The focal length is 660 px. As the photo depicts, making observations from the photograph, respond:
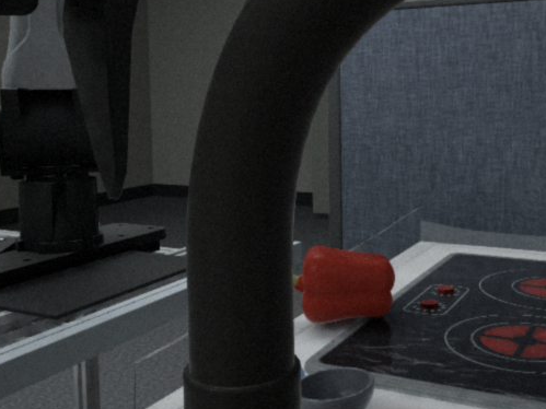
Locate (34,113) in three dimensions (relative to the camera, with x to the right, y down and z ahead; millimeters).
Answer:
(-186, -73, 543)

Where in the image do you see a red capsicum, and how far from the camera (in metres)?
[361, 285], 0.411 metres

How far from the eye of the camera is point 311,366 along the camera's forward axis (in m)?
0.356

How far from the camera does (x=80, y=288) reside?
0.519 meters

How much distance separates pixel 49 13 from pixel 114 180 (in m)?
0.396

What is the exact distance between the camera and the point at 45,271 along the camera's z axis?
558 mm

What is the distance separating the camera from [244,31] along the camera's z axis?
0.426ft

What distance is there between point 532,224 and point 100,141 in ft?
1.917

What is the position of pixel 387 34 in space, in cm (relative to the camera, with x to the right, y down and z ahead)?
(13.0, -19.3, 72.5)

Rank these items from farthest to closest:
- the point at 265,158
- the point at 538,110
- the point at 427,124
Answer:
the point at 427,124
the point at 538,110
the point at 265,158

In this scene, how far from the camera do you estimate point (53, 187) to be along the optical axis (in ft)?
1.876

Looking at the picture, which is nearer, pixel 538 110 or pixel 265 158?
pixel 265 158

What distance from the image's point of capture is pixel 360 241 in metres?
0.782

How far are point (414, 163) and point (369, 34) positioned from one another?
0.515 feet

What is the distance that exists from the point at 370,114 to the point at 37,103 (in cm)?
36.2

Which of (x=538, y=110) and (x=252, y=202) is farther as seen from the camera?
(x=538, y=110)

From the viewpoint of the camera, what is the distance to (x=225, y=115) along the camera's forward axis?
0.134 meters

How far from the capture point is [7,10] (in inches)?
8.51
